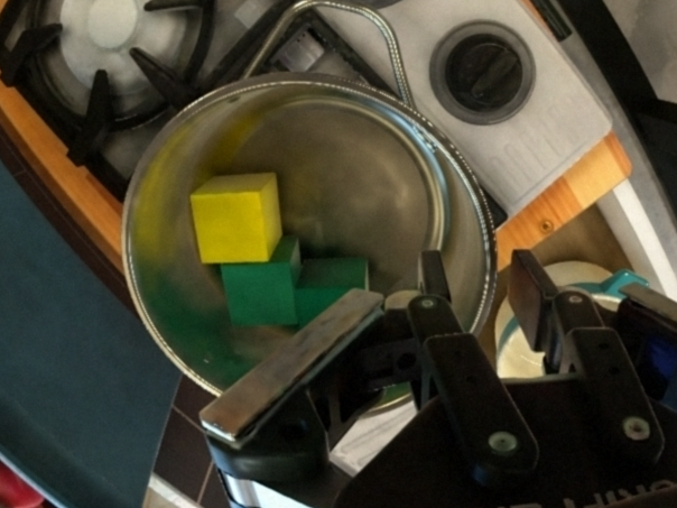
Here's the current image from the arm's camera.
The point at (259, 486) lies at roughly 8.2 cm from the camera.
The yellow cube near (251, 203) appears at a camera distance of 17.7 cm.
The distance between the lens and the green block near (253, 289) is 19.2 cm.
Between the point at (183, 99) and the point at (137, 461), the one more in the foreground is the point at (137, 461).
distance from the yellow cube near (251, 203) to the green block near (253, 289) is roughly 3.7 cm
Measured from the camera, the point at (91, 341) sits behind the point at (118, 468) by 3.5 cm.
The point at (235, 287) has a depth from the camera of 19.1 cm.
